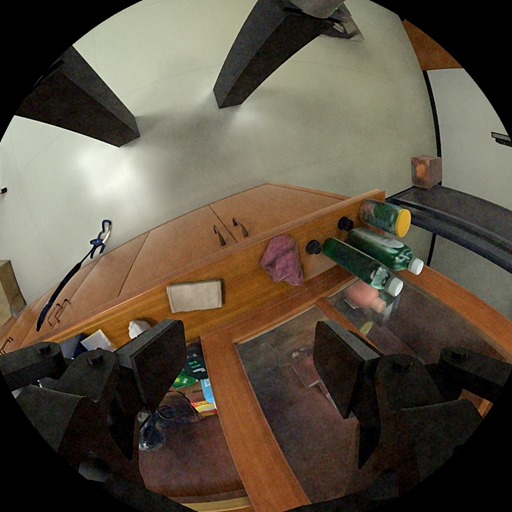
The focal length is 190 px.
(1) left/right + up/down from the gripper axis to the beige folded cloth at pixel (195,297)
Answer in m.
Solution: 0.111 meters to the left, 0.044 meters down
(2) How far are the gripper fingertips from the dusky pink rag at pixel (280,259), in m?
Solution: 0.303 meters
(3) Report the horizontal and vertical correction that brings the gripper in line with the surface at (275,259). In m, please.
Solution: 0.041 meters to the right, 0.028 meters up
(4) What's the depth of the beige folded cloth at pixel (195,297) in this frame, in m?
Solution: 0.346 meters
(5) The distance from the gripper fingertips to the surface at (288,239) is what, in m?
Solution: 0.318 meters
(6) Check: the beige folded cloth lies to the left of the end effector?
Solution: Yes
